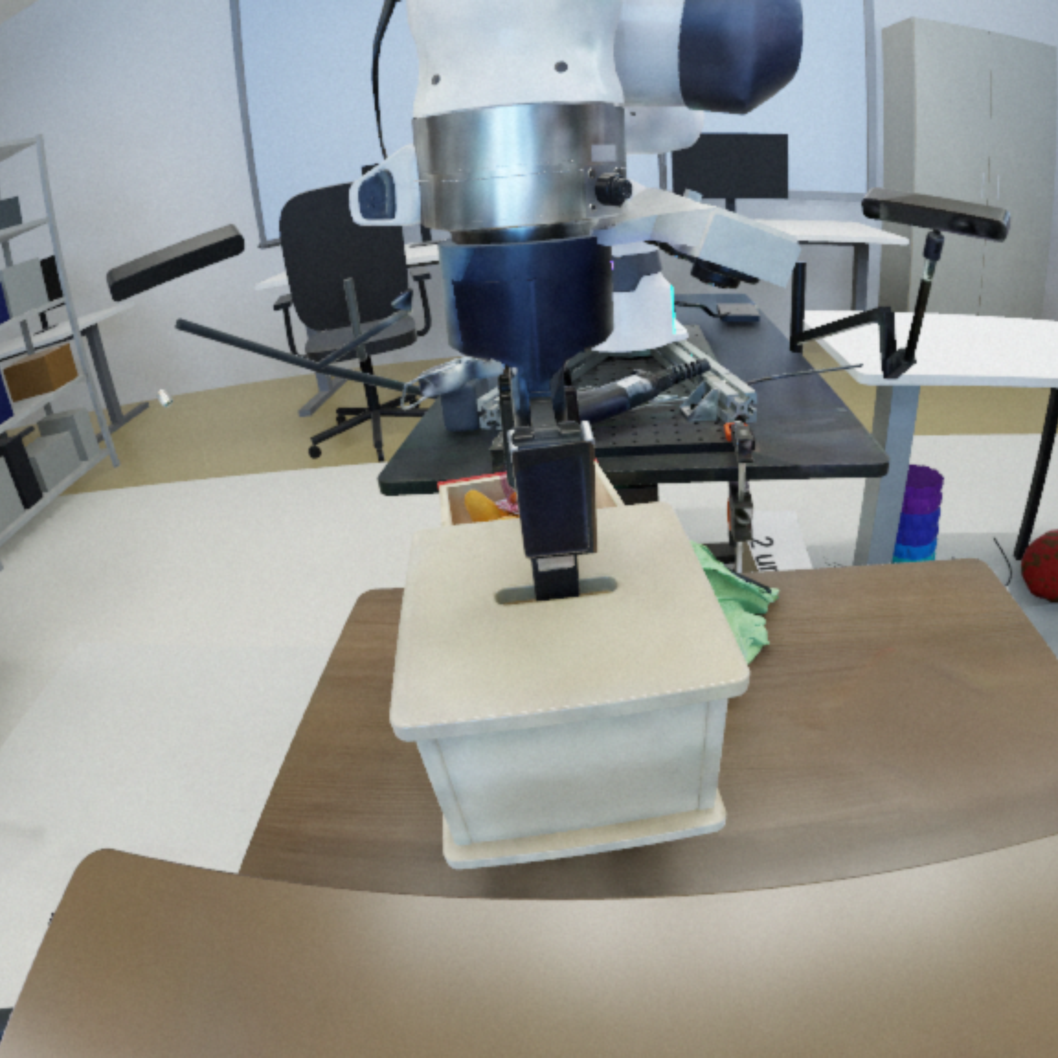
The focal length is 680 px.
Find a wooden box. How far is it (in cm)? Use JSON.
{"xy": [480, 698], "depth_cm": 26.4}
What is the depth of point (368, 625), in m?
0.59
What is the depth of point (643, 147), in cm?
83.4
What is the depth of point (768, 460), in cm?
75.6
